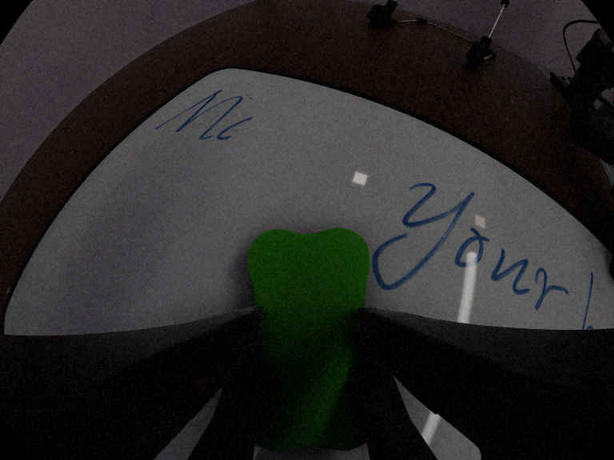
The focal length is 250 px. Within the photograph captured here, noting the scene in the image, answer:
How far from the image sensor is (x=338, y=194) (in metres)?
0.11

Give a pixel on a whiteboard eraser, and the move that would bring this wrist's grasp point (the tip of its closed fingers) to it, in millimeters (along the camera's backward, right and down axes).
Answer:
(302, 403), offset (15, -2, 18)

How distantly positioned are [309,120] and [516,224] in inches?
5.17

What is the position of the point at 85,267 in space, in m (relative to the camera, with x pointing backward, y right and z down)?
(-0.091, -0.115, 0.019)

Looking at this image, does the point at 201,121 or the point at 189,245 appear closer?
the point at 189,245

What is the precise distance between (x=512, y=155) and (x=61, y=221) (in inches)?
12.58

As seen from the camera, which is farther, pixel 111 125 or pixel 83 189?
pixel 111 125

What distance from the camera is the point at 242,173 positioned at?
11.5cm

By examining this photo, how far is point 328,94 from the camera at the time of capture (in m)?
0.15

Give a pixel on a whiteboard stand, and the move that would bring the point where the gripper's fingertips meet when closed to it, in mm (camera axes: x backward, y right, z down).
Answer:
(377, 17), offset (-168, 96, -321)

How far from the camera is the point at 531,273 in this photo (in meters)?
0.09

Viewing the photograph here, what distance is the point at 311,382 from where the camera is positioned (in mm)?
59

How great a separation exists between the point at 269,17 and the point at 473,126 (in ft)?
1.19

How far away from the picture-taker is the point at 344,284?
0.239ft

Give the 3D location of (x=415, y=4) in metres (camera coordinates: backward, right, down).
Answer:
(-0.380, 0.264, -0.551)

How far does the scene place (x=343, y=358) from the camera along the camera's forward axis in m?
0.06

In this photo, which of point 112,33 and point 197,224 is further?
point 112,33

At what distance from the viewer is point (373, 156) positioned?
4.70 inches

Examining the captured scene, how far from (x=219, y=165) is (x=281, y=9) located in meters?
0.43
